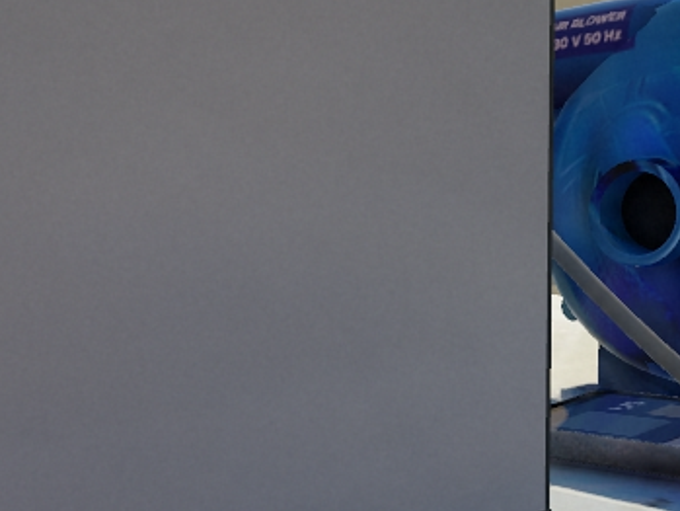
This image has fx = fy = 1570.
Which of the spot at (53, 117) or the power cord at (673, 365) is the shorter distance from the camera? -> the spot at (53, 117)
What is the distance between the spot at (16, 217) and the power cord at (673, 365), measured point to point in centimetres? -> 22.0 centimetres
Please report the distance between the lens and the spot at (599, 217). Measure in centimetres. -> 59.9 centimetres
Determine the distance from the spot at (599, 217) to the spot at (88, 39). Measure in centimetres. -> 33.5 centimetres
is the camera less than 20 centimetres away from the spot at (88, 39)
Yes or no? -> no
Determine whether the spot at (640, 49) is positioned farther from the camera than the spot at (16, 217). Yes or no? -> yes
how far away is the spot at (53, 117) from the spot at (679, 119)
Measure in centimetres. -> 34.5 centimetres
